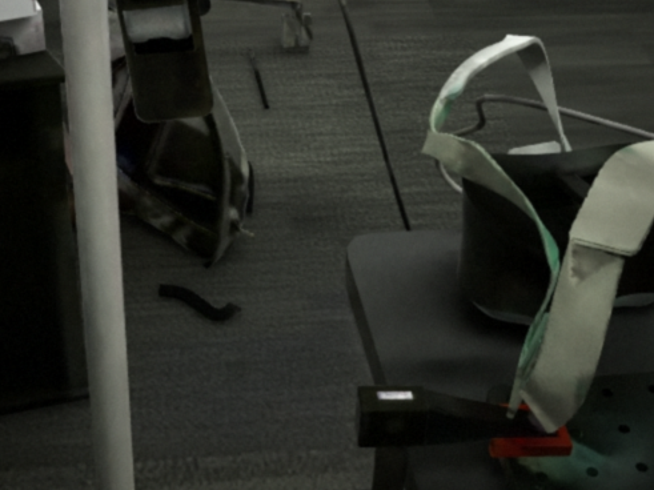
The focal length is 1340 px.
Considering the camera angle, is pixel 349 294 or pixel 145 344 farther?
pixel 145 344

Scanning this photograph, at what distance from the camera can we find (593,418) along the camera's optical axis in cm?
67.6

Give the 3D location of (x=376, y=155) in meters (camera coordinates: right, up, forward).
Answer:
(0.079, 0.143, 2.143)

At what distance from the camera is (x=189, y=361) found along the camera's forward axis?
175.5cm

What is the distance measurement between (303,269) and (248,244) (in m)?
0.095

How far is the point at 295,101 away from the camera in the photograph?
7.382 feet

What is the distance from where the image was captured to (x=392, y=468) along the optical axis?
0.663 meters

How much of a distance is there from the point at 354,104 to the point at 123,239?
0.515m

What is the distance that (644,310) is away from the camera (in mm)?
763

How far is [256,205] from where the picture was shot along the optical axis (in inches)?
79.62

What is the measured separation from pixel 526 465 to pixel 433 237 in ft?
0.633

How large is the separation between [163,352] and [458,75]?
1185mm

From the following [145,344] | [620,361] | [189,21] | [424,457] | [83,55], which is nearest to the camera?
[189,21]

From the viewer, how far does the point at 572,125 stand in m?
2.242

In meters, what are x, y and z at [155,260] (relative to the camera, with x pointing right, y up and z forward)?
(-0.244, -0.022, 1.910)

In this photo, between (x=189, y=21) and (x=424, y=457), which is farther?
(x=424, y=457)

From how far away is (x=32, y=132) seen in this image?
146.8 centimetres
